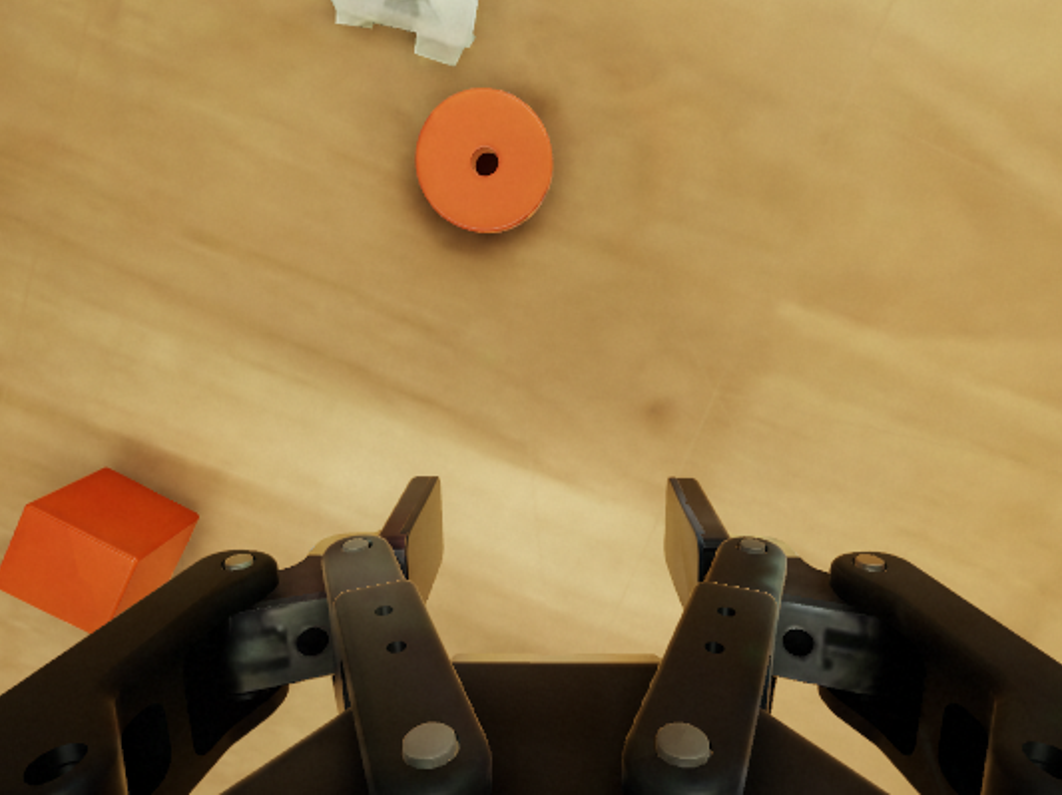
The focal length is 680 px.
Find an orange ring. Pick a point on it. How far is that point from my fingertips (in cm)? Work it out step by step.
Where the fingertips would meet: at (553, 510), depth ≈ 17.0 cm
Orange ring: at (497, 114), depth ≈ 17.9 cm
Forward = object depth − fingertip depth = 17.9 − 17.0 = 0.9 cm
Right of the fingertips ≈ -1.5 cm
Down from the fingertips ≈ -10.3 cm
Straight-line distance = √(forward² + right² + down²) = √(0.9² + (-1.5)² + (-10.3)²) = 10.4 cm
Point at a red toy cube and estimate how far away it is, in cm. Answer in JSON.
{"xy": [132, 527], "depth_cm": 19.3}
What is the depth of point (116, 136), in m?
0.192
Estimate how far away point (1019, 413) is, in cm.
20.4
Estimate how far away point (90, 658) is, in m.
0.088
